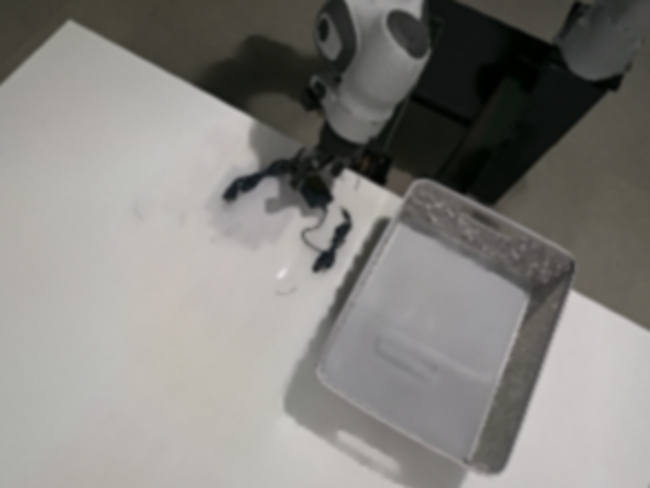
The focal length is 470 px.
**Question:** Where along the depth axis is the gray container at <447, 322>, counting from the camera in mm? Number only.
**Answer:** 811

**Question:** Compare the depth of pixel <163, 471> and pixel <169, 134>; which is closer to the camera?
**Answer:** pixel <163, 471>

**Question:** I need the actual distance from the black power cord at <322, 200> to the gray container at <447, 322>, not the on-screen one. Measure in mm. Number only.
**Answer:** 300

